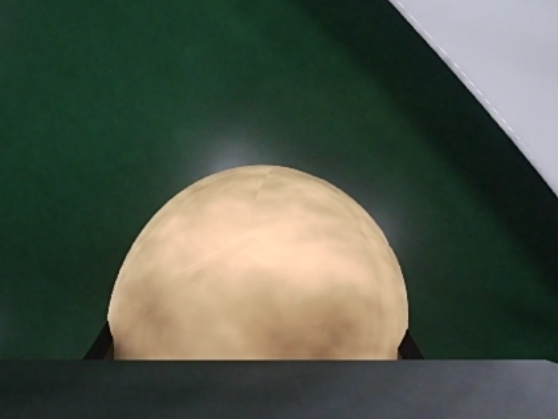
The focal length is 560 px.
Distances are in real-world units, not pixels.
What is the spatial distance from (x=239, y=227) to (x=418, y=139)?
0.221 feet

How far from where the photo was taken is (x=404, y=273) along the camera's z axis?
0.20 meters

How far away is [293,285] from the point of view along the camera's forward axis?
0.418 ft

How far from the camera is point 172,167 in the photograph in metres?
0.20

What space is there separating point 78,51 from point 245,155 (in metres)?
0.06

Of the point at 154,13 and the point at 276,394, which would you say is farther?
the point at 154,13

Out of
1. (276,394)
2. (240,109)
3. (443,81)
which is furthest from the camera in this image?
(240,109)

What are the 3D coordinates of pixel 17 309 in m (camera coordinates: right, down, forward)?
(-0.120, 0.046, 0.260)

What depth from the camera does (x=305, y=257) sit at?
5.13 inches

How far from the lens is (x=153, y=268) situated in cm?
13.9

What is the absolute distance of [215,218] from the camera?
13.7 cm

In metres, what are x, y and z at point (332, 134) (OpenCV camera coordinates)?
(0.017, -0.024, 0.175)

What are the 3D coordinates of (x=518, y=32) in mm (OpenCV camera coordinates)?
(49, -36, 112)

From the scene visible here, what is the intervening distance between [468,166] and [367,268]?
0.06m

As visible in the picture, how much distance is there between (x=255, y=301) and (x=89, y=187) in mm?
111

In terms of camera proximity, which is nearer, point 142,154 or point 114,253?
point 142,154

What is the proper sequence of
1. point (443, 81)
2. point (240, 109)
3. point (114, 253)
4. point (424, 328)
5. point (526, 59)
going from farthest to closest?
point (114, 253) > point (424, 328) > point (240, 109) > point (443, 81) > point (526, 59)

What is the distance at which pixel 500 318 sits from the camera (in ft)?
0.64

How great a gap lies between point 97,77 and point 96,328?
0.12 meters

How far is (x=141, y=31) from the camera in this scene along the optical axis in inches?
6.83

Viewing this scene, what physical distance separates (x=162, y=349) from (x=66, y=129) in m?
0.10

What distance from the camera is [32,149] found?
20.9 centimetres
